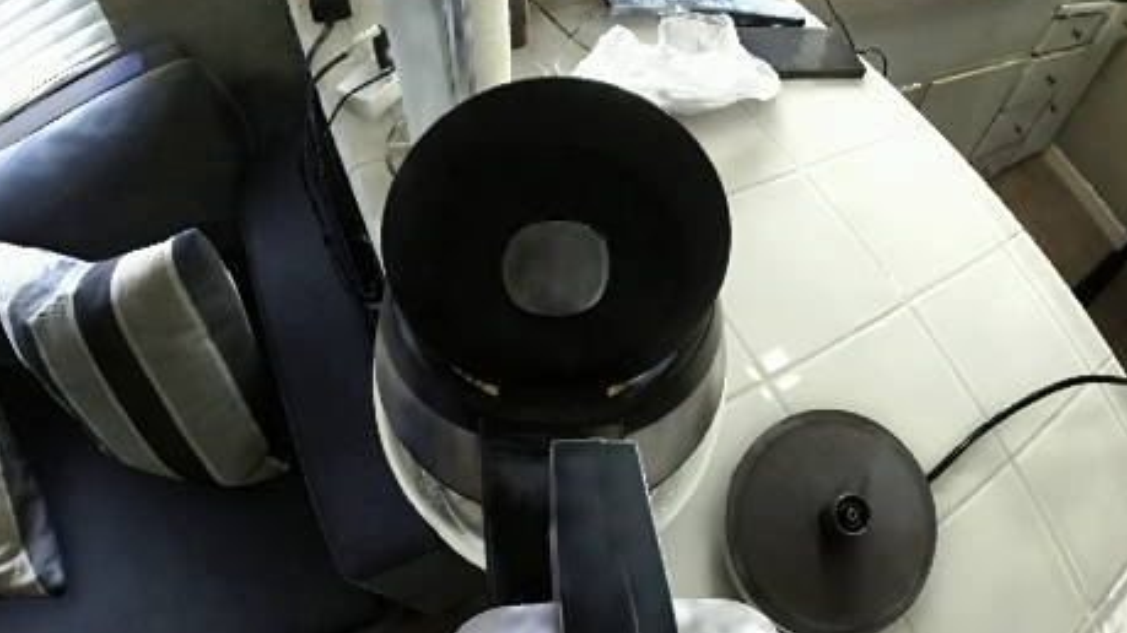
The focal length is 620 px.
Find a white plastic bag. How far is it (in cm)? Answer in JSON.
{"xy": [693, 74], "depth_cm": 50.1}
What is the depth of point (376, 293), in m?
1.54
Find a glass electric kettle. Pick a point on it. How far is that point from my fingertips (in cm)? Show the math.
Where the fingertips would meet: pixel (586, 490), depth: about 8.9 cm
Glass electric kettle: pixel (502, 295), depth: about 15.7 cm
Ahead = object depth - fingertip depth = 15.7 - 8.9 = 6.8 cm
Right of the fingertips: about -1.4 cm
Down from the fingertips: about -3.1 cm
Total distance = sqrt(ahead^2 + right^2 + down^2) = sqrt(6.8^2 + (-1.4)^2 + (-3.1)^2) = 7.6 cm
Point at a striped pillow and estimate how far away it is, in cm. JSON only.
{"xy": [173, 410], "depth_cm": 69.9}
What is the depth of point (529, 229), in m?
0.15
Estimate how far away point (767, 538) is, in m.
0.33
